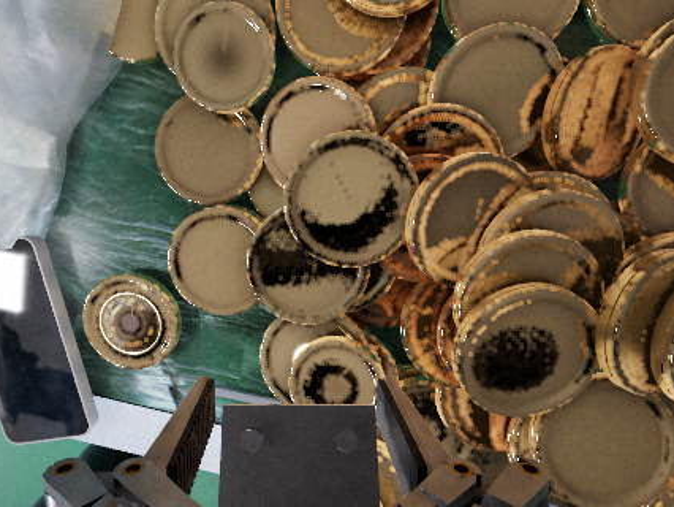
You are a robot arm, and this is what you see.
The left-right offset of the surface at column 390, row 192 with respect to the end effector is 5.1 cm to the right.
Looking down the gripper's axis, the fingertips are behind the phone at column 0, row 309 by 10.9 cm.
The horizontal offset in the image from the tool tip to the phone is 22.0 cm to the left.
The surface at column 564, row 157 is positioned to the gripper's right.
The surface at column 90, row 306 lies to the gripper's left.
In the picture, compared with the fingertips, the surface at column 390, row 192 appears higher.
